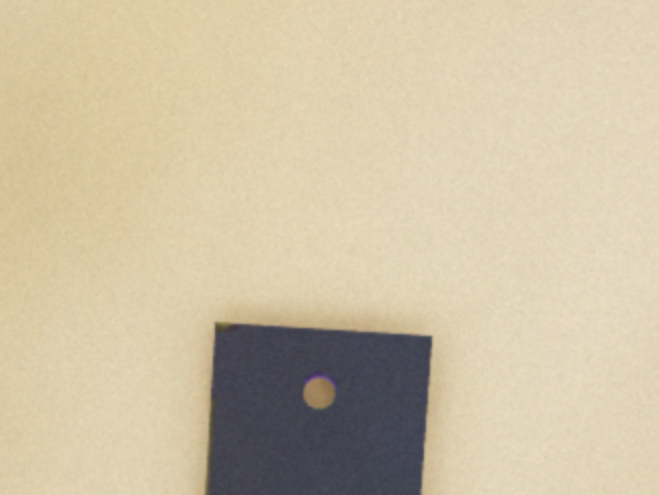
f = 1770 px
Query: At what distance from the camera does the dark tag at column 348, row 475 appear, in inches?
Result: 10.0
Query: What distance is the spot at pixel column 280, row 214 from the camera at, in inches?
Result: 10.1
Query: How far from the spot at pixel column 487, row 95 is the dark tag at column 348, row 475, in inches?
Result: 2.3
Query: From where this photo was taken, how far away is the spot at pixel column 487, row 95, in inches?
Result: 10.1
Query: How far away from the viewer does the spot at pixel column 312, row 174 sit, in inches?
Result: 10.1
